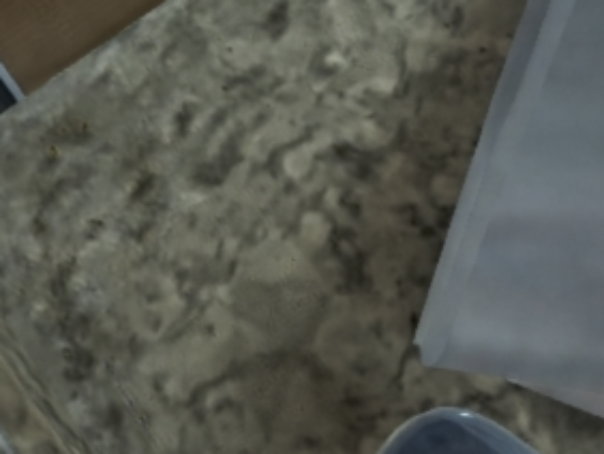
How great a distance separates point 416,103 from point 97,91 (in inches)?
3.89

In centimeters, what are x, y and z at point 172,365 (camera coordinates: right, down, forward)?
(-3.9, 4.2, 36.6)

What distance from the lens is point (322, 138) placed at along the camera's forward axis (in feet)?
1.233

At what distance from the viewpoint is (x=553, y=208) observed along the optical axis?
75 millimetres

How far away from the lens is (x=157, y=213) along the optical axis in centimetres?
37.5

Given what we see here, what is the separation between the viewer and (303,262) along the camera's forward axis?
1.213ft

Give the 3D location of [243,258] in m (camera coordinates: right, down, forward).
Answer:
(-0.018, 0.010, 0.371)

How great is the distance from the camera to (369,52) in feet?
1.246

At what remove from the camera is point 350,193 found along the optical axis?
1.222 ft

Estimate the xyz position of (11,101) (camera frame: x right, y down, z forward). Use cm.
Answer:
(-29.8, -12.8, 127.6)

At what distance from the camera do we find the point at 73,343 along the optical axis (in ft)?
1.211

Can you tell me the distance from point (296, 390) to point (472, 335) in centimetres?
23.7

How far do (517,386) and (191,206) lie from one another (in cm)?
11.3

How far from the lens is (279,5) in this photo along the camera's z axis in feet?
1.259

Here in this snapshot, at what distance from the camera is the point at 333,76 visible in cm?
37.9
